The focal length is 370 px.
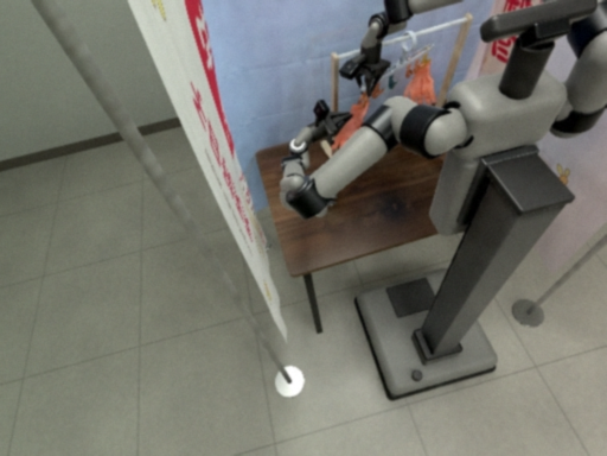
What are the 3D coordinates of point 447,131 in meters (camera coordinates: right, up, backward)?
(0.266, 0.178, -0.674)

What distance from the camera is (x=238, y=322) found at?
1.897 meters

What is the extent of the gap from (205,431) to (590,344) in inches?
69.93

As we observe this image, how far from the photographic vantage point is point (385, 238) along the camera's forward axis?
48.23 inches

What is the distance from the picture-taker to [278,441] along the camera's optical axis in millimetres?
1574

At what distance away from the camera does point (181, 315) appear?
1.955 metres

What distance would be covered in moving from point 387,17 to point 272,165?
72.0 centimetres

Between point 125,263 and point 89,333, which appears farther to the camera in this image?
point 125,263

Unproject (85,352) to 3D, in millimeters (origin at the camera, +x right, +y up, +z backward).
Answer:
(-1130, -644, -1898)

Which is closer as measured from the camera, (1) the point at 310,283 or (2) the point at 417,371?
(1) the point at 310,283

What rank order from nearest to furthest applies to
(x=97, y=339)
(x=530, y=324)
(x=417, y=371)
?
(x=417, y=371), (x=530, y=324), (x=97, y=339)

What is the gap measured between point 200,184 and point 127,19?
1.065 m

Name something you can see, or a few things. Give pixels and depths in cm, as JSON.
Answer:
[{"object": "white plastic hanger", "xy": [415, 55], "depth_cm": 119.7}, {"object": "wooden drying rack", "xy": [460, 38], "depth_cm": 114.3}]

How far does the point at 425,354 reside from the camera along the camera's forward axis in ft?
4.745

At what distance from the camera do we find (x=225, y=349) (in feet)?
5.984

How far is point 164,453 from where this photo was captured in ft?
5.237

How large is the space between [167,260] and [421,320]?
1.451 meters

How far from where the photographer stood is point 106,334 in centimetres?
194.2
